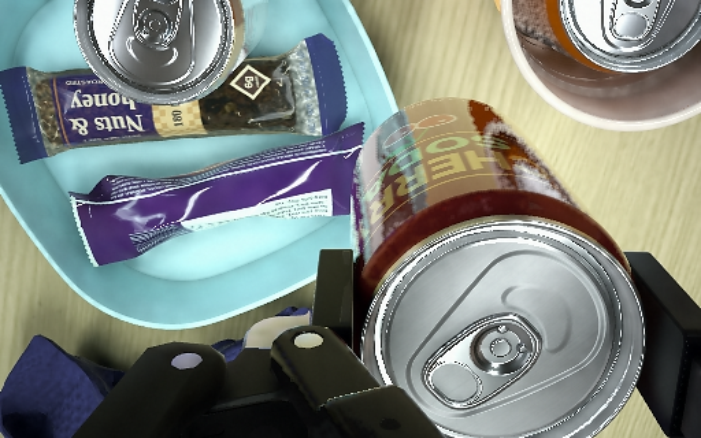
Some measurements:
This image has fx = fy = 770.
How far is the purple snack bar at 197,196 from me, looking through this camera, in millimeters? Roughly 354 millimeters.
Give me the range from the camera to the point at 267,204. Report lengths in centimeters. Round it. Roughly 36 centimeters.
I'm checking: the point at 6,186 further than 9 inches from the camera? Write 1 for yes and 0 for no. 1
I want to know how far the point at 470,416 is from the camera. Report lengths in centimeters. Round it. 15 centimeters from the camera.
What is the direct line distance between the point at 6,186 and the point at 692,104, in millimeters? I'd say 294 millimeters.
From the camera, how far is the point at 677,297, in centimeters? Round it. 14 centimeters, roughly.
